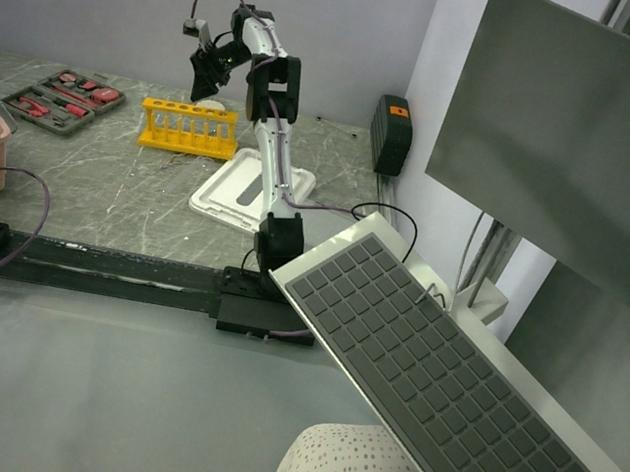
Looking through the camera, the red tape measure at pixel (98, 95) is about 1.57 m away.
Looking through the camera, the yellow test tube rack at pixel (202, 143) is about 1.50 m away.
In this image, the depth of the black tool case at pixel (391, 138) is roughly 1.53 m.
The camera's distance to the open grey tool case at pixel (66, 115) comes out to 1.49 m.
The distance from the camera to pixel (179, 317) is 1.10 m.
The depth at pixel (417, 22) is 1.59 m.
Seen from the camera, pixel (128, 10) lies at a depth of 1.61 m.
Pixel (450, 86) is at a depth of 1.31 m.
